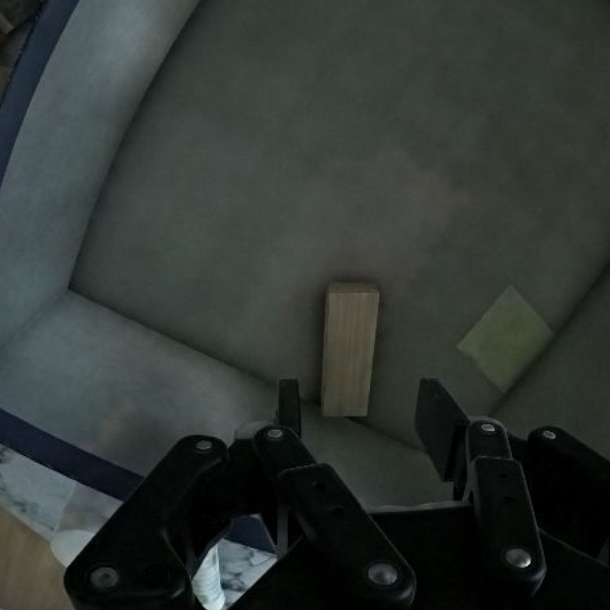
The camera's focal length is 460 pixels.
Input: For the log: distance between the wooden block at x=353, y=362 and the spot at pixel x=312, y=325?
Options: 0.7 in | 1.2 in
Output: 1.2 in
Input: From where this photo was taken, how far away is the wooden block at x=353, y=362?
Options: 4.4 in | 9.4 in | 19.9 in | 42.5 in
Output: 9.4 in
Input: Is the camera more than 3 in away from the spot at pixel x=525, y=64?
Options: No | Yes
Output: Yes
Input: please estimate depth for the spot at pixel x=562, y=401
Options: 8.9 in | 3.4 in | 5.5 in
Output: 8.9 in
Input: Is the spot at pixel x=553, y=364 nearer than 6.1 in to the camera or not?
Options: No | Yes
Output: No
